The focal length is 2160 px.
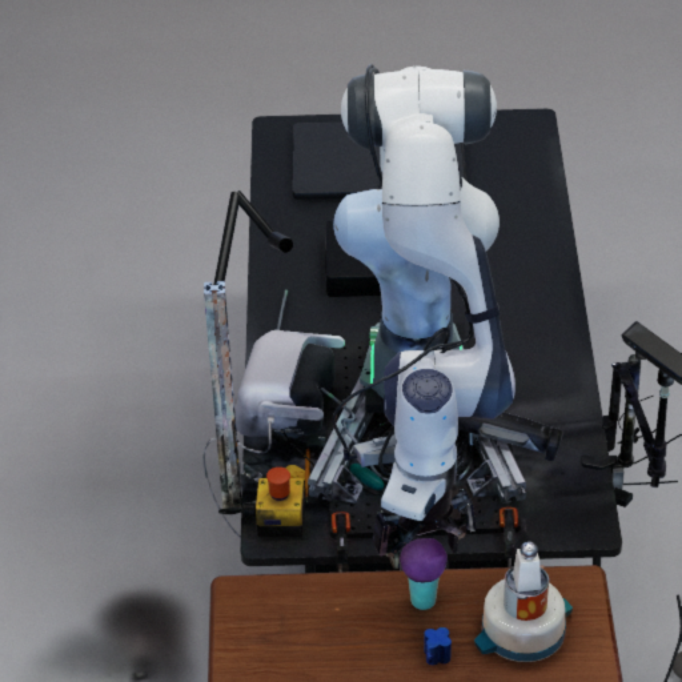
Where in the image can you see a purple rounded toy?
[417,560]

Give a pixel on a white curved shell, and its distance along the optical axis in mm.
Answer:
(279, 382), 3540 mm

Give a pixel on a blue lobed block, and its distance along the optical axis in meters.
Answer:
(436, 645), 3.138 meters

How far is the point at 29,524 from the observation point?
14.465 feet

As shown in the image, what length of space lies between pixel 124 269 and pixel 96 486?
0.703 meters

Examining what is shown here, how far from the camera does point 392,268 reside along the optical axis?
3.367m

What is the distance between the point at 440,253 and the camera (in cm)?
299.1

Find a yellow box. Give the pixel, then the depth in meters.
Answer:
(280, 502), 3.400 meters

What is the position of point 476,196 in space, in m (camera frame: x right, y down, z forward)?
(0.208, -0.223, 3.329)

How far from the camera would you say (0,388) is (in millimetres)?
4715

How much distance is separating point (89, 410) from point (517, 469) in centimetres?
146.2

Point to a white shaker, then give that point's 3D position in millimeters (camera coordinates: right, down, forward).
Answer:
(528, 566), at (268, 323, 3090)

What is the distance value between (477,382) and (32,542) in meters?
1.616

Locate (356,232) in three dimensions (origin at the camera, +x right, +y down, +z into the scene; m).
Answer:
(0.024, -0.167, 3.330)

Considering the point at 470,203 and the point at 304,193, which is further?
the point at 304,193

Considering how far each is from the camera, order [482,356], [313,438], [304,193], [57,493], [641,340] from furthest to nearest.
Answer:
[57,493], [304,193], [313,438], [641,340], [482,356]

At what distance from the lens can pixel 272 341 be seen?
3.619 meters

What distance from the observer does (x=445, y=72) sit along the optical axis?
10.034 ft

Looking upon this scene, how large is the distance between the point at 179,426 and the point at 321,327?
2.933ft

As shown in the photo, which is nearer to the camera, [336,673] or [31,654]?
[336,673]

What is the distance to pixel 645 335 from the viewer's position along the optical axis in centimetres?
329.6

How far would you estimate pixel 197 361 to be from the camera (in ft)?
15.647

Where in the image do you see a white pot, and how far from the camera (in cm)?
(509, 636), 313.5 cm
